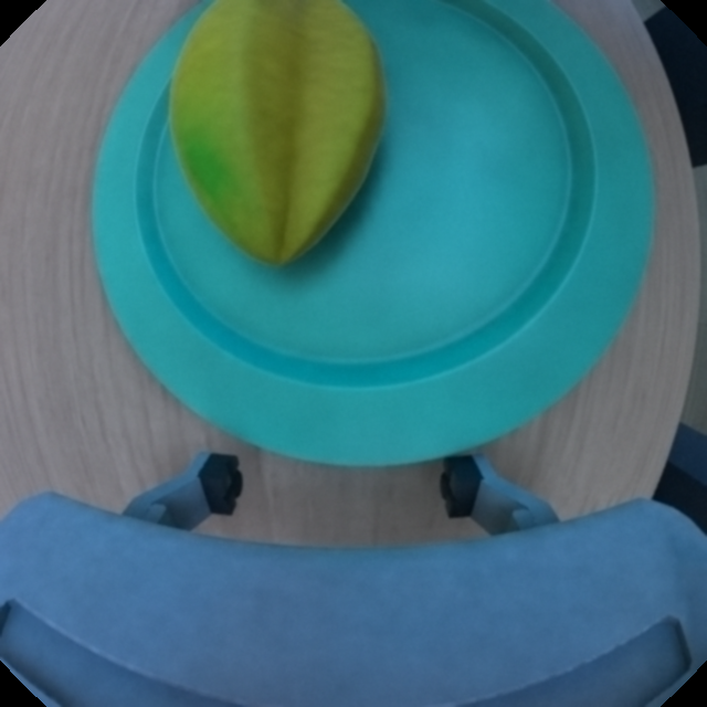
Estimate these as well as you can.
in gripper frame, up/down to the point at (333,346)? 1.7 inches up.
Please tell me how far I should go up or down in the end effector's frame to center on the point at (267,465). 0.7 inches down.
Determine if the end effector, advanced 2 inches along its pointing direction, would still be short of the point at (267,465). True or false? False.
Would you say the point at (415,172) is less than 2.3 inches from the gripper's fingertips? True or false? False.
